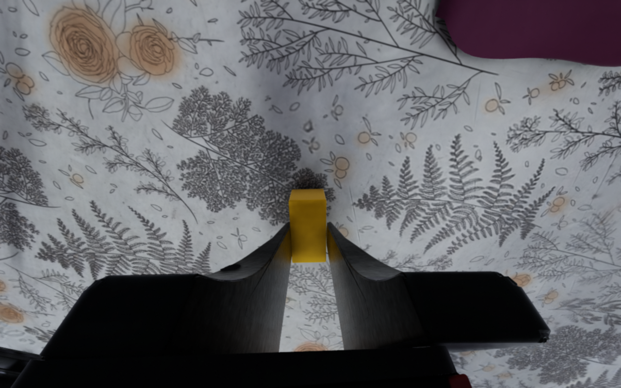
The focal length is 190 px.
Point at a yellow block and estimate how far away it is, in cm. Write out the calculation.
Pixel: (302, 221)
Edges: (307, 189), (308, 262)
Size in pixels = √((308 - 307)² + (262 - 189)²) = 73 px
Real size ≈ 5.4 cm
Distance = focal length · real size / size in pixels = 190 · 5.4 / 73 = 14.1 cm
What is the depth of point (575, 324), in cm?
21.0
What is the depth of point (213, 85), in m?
0.13
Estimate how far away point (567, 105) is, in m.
0.13
